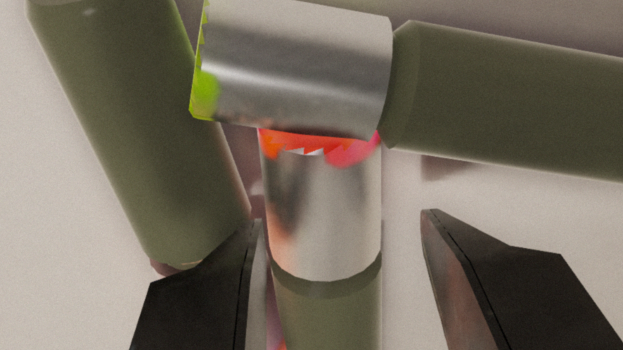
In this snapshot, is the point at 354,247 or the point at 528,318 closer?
the point at 528,318

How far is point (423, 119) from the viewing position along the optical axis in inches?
4.79

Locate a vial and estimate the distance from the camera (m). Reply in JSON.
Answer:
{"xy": [344, 257], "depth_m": 0.138}

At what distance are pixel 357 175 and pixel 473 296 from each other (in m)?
0.037

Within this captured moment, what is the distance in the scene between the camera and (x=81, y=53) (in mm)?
112

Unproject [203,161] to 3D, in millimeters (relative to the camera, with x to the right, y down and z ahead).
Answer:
(-16, -2, 128)

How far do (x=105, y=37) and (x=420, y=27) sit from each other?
4.5 cm

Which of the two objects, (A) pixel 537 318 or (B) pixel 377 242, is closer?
(A) pixel 537 318

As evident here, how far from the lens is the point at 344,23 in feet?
0.395

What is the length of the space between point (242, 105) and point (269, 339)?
0.170 ft

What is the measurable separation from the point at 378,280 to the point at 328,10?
5.1cm

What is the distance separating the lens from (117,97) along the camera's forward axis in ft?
0.382

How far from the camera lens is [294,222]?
0.439 feet

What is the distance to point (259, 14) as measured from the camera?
118 mm

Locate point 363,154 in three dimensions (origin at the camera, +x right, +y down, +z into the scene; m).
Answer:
(0.008, -0.003, 0.127)

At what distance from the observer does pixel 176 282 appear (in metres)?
0.103

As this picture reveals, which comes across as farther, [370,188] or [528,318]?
[370,188]

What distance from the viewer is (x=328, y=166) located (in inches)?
4.95
